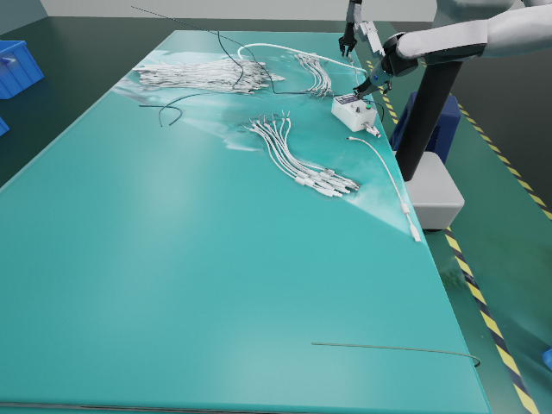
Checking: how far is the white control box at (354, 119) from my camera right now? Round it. around 94 cm
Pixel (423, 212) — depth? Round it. around 140 cm
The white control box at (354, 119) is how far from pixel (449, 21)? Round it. around 48 cm
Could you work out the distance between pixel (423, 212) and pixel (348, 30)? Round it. around 98 cm
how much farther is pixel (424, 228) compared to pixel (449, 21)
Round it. around 56 cm
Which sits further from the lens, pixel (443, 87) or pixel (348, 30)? pixel (348, 30)
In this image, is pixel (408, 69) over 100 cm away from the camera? no
